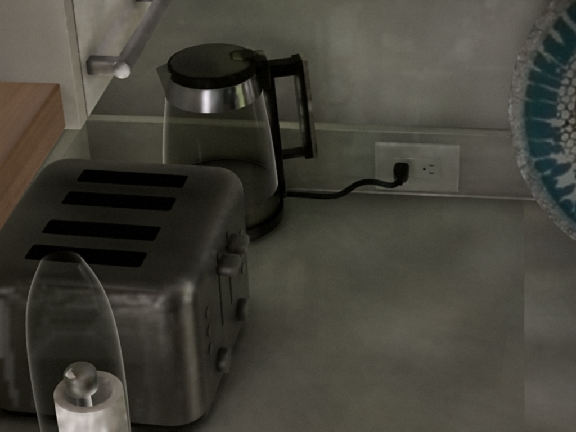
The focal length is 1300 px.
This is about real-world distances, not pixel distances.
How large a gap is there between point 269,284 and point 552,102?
450 mm

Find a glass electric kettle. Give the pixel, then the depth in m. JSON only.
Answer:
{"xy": [208, 101], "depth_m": 1.740}

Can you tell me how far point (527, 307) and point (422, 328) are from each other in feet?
0.472

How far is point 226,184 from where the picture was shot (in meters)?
1.579

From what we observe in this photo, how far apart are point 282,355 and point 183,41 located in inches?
20.95

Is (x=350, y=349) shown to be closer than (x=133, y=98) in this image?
Yes

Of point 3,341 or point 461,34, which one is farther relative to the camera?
point 461,34

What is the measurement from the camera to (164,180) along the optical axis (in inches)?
63.37

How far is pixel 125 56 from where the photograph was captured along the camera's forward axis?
1074 mm

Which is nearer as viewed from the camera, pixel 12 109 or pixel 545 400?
pixel 12 109

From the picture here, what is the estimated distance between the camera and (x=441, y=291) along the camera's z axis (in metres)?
1.711

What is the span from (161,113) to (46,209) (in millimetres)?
451

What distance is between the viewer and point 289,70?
1.795 metres

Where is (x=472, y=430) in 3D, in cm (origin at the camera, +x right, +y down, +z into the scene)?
(20.8, 24.1, 146.9)

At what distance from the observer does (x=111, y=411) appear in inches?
42.12

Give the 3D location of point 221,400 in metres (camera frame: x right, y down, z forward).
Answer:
(-0.078, 0.217, 1.532)

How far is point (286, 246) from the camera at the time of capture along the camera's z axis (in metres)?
1.823

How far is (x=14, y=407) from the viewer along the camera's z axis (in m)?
1.505
